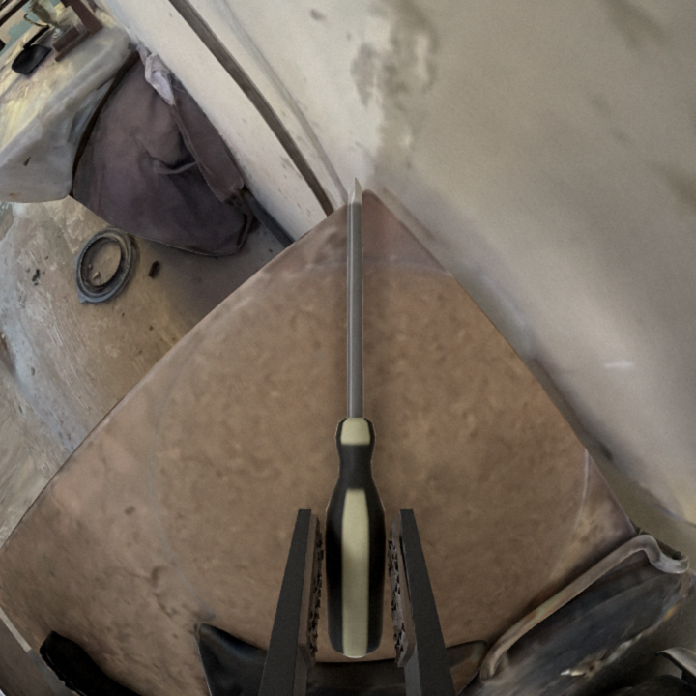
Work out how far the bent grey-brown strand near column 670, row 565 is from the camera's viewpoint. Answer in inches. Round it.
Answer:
5
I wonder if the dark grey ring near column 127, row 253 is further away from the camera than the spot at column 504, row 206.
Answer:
Yes.
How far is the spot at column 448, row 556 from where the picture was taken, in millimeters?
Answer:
136
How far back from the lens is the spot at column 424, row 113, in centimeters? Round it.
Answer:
16
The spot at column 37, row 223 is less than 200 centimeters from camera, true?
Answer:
Yes.
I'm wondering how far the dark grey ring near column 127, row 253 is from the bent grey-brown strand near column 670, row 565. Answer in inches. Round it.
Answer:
49
